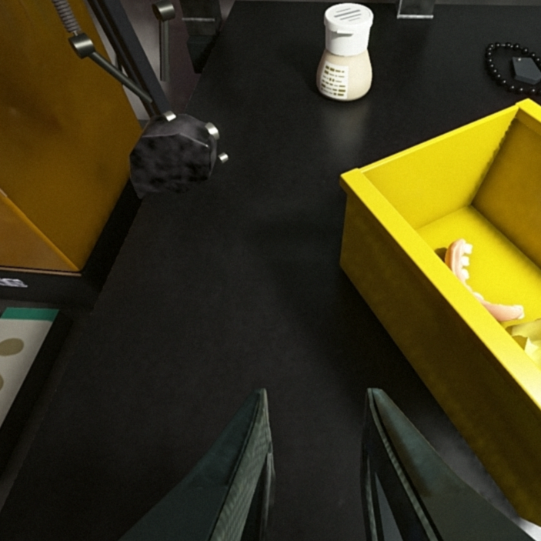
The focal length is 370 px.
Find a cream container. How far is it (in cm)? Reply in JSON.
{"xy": [355, 69], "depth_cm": 30.7}
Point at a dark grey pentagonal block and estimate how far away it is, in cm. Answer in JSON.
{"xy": [525, 73], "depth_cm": 33.7}
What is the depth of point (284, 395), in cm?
19.1
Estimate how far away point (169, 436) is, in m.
0.18
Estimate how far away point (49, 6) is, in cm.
29.9
